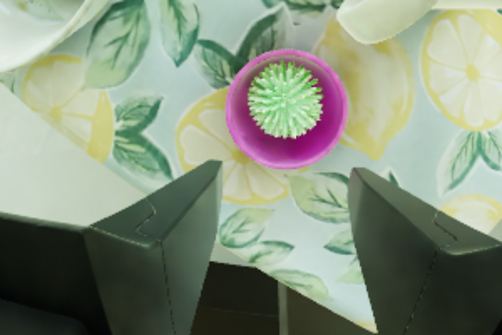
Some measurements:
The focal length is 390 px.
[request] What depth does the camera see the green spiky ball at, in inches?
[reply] roughly 7.2 inches
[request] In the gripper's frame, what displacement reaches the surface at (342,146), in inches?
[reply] right 1.5 inches / down 1.4 inches / forward 4.2 inches
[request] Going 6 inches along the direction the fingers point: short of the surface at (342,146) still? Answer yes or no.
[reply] no
